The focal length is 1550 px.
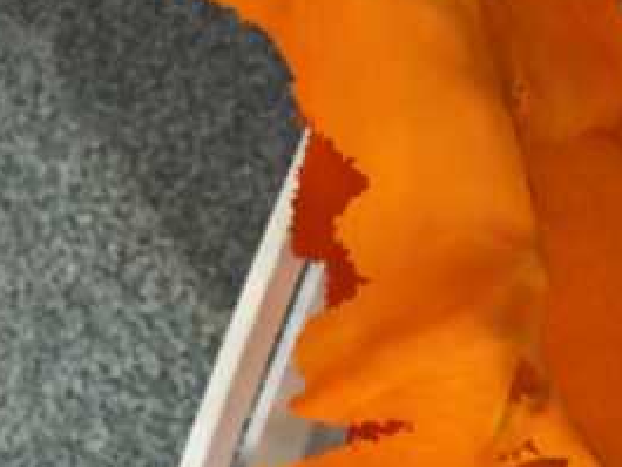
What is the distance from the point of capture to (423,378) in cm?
31.5

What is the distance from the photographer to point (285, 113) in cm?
127.2

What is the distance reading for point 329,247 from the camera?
39.7 cm

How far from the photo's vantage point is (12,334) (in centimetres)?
127.9

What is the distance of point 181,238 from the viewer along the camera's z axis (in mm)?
1273

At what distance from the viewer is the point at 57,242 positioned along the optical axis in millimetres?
1280

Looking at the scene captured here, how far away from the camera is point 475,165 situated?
1.080 ft

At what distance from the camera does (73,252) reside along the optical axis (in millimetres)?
1279

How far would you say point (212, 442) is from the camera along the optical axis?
451 mm
